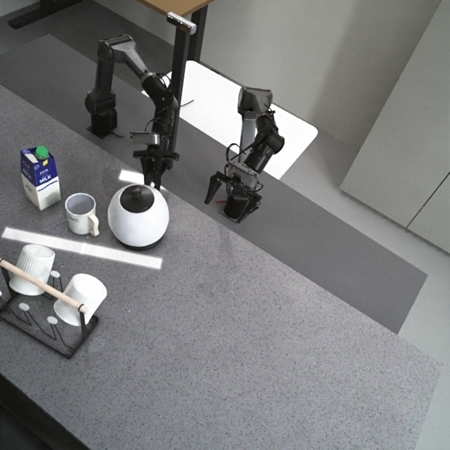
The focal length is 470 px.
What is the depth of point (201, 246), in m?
1.429
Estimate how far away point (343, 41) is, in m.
2.770
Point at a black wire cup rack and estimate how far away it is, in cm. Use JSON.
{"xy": [61, 296], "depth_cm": 105.7}
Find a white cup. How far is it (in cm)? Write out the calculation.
Pixel: (85, 214)
Opposite edges: (78, 193), (84, 234)
Apparent size = √((84 − 78)² + (234 − 193)²) = 41 px
Physical size ≈ 12.0 cm
Depth = focal length × physical size / apparent size = 470 × 12.0 / 41 = 137.6 cm
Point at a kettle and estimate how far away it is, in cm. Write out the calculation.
Pixel: (147, 224)
Opposite edges: (113, 232), (165, 201)
Apparent size = √((165 − 113)² + (232 − 201)²) = 61 px
Physical size ≈ 16.8 cm
Depth = focal length × physical size / apparent size = 470 × 16.8 / 61 = 129.4 cm
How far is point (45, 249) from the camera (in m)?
1.174
